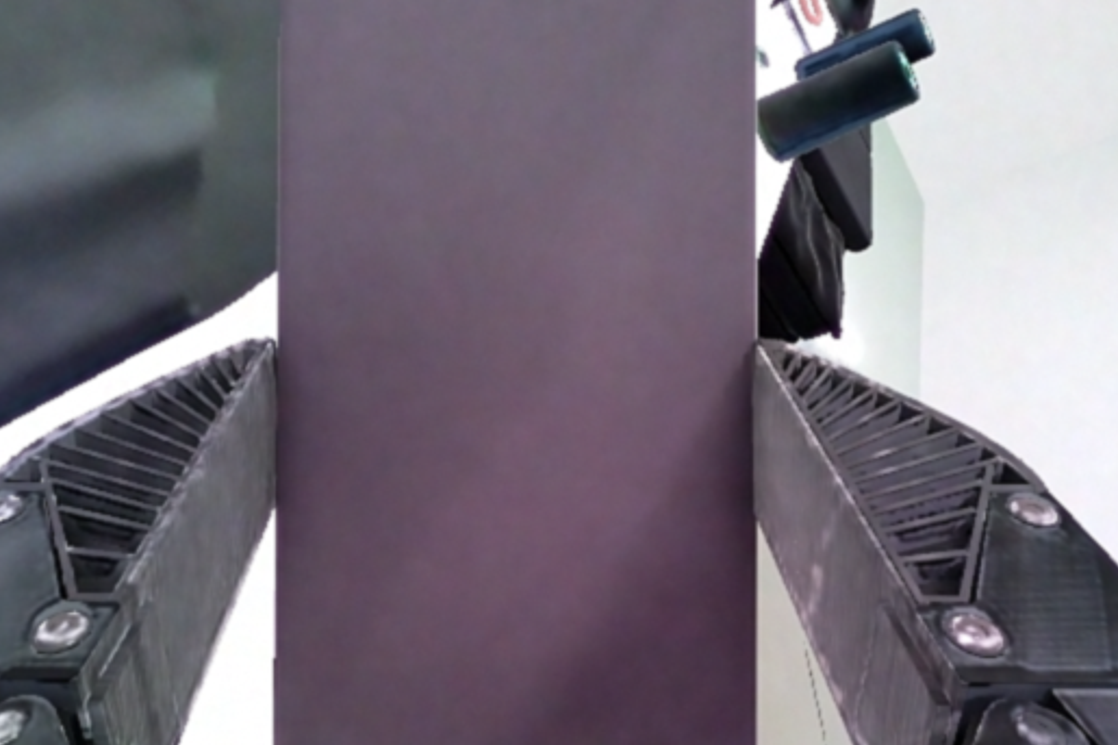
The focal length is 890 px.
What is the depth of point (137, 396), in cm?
12.5
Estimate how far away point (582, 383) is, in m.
0.142
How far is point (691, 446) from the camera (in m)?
0.142
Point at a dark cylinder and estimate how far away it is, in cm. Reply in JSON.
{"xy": [849, 94], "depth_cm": 65.9}
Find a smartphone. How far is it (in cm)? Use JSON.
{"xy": [435, 426], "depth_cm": 14.2}
